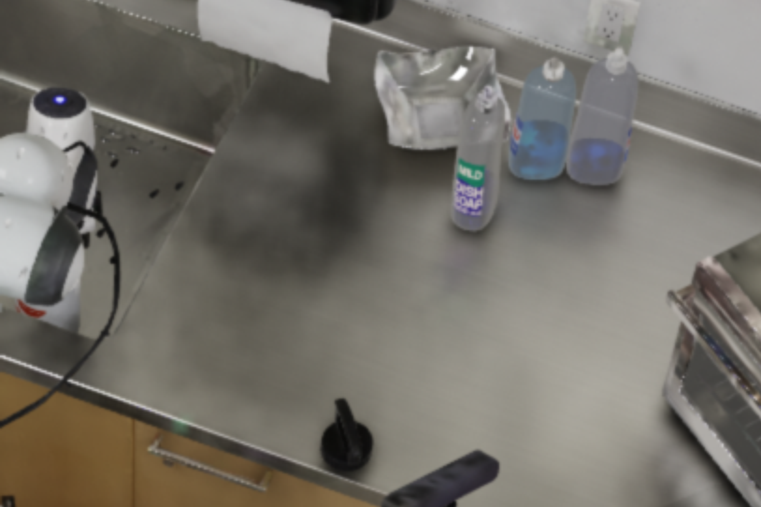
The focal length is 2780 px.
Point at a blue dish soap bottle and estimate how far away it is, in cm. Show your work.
Location: (539, 154)
Edges: (516, 119), (572, 127)
Apparent size = sqrt((572 - 516)^2 + (127 - 119)^2) = 57 px
Actual size ≈ 8.0 cm
Distance from the camera = focal length * actual size / apparent size = 2780 * 8.0 / 57 = 390.2 cm
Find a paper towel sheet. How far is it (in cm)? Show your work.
Location: (258, 12)
Edges: (198, 2), (327, 46)
Apparent size = sqrt((327 - 198)^2 + (46 - 2)^2) = 136 px
Actual size ≈ 19.1 cm
Distance from the camera = focal length * actual size / apparent size = 2780 * 19.1 / 136 = 390.4 cm
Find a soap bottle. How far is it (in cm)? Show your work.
Location: (604, 144)
Edges: (578, 111), (631, 120)
Apparent size = sqrt((631 - 578)^2 + (120 - 111)^2) = 54 px
Actual size ≈ 7.7 cm
Distance from the camera = focal length * actual size / apparent size = 2780 * 7.7 / 54 = 396.4 cm
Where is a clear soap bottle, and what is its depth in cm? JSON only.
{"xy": [475, 193], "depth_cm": 385.1}
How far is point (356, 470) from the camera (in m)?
3.667
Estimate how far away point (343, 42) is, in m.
4.096
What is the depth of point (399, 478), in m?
3.669
